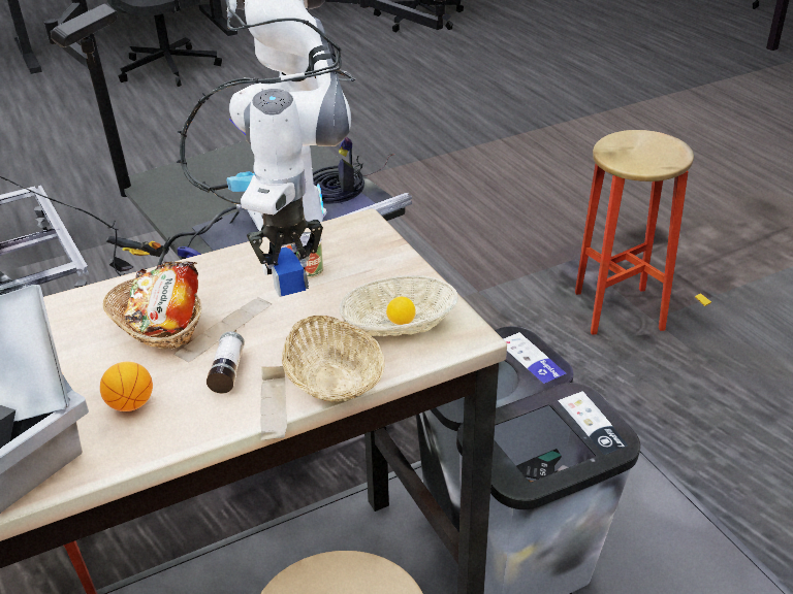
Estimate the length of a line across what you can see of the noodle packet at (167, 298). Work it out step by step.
Real span ~ 13.1 cm
Edges: (129, 298), (195, 298)
Apparent span = 195 - 129 = 66 px
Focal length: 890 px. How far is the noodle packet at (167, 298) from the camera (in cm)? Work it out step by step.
Distance = focal length * real span / apparent span = 890 * 13.1 / 66 = 176.7 cm
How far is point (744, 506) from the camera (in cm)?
263.4
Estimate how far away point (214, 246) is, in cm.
219.9
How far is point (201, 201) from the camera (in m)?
2.394
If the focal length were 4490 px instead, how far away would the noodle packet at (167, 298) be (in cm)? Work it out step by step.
Distance = focal length * real span / apparent span = 4490 * 13.1 / 66 = 891.2 cm
